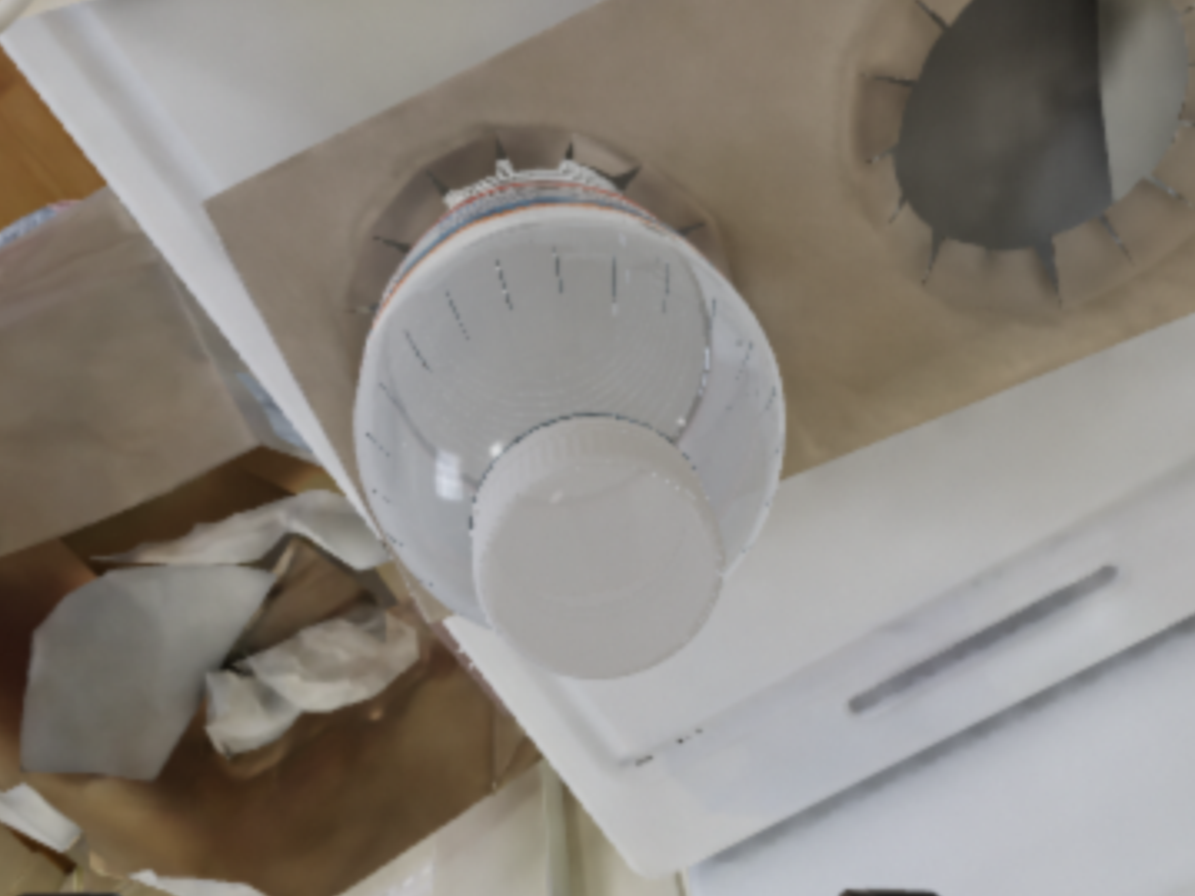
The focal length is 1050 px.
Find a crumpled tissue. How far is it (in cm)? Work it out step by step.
Pixel: (347, 661)
Edge pixels: (206, 724), (412, 628)
Size in pixels = √((412 - 206)² + (724 - 628)²) = 227 px
Physical size ≈ 13.3 cm
Distance from the camera = focal length × physical size / size in pixels = 1050 × 13.3 / 227 = 61.5 cm
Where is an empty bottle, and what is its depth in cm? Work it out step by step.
Pixel: (567, 281)
Edge pixels: (353, 426), (765, 338)
Size in pixels = √((765 - 353)² + (426 - 338)²) = 421 px
Physical size ≈ 5.8 cm
Distance from the camera = focal length × physical size / size in pixels = 1050 × 5.8 / 421 = 14.5 cm
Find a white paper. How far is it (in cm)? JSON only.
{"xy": [128, 644], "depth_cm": 53.5}
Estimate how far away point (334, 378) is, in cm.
23.1
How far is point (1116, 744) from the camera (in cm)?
34.1
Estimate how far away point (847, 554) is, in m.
0.33
